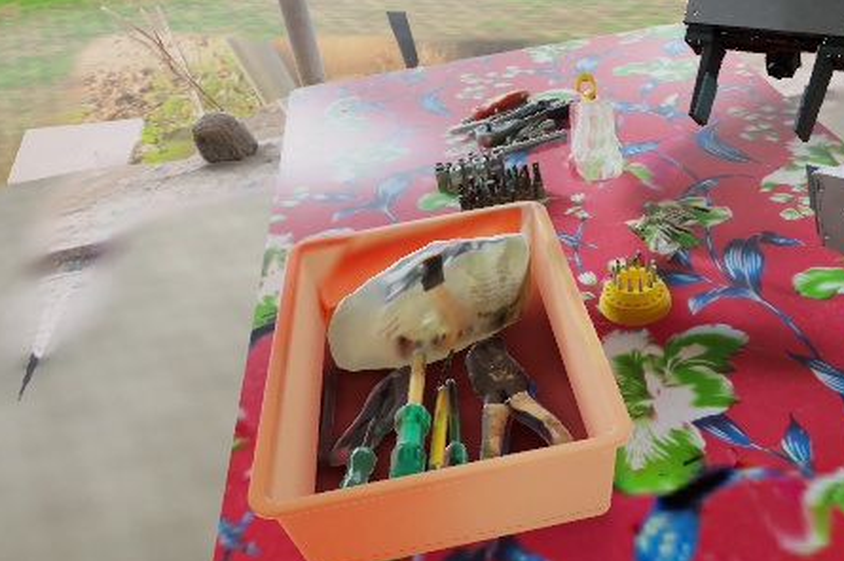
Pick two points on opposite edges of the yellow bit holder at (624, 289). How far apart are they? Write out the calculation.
True size ~ 5.0 cm
Opposite edges: (603, 290), (667, 290)
Size in the image = 667 - 603 = 64 px
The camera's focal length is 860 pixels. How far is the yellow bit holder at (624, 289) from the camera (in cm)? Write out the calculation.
Depth = focal length * true size / size in the image = 860 * 5.0 / 64 = 67.2 cm
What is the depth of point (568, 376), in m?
0.603
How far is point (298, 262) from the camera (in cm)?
66.0
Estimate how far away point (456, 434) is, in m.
0.547
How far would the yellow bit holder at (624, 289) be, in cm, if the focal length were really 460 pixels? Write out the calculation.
Depth = focal length * true size / size in the image = 460 * 5.0 / 64 = 35.9 cm
